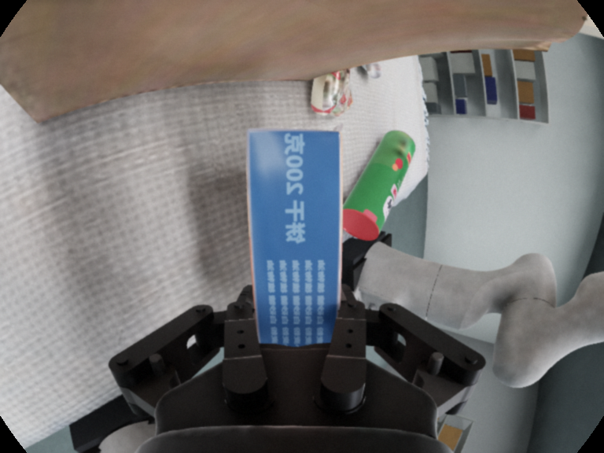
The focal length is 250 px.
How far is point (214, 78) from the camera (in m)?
0.168
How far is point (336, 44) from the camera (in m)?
0.137
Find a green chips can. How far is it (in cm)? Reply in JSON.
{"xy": [381, 195], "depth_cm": 33.0}
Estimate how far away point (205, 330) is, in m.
0.101
